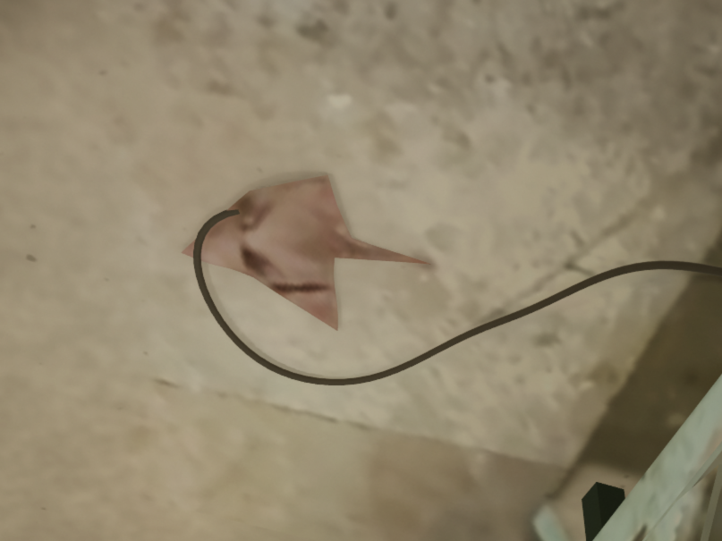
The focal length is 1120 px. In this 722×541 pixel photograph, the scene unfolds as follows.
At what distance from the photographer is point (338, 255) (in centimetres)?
131.6

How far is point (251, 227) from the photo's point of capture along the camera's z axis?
127.5 cm

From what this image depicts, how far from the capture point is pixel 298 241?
1280 mm

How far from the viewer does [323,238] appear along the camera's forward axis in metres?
1.29

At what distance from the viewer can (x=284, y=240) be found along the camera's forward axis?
127.3 centimetres

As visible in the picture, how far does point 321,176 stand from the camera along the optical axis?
4.047 ft

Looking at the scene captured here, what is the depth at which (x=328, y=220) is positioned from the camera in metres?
1.27

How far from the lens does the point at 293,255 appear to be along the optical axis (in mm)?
1297
